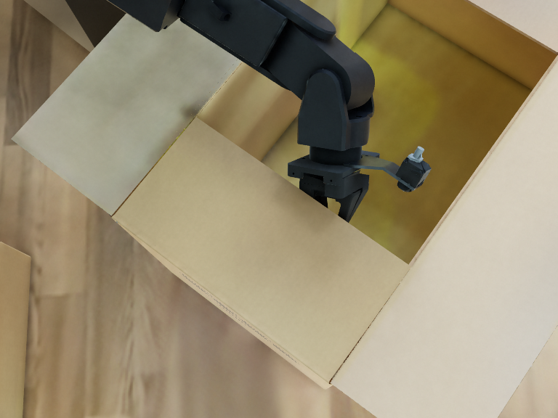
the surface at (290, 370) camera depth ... 99.0 centimetres
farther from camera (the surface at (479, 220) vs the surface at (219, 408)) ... The surface at (219, 408)
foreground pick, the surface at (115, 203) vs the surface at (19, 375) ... The surface at (115, 203)
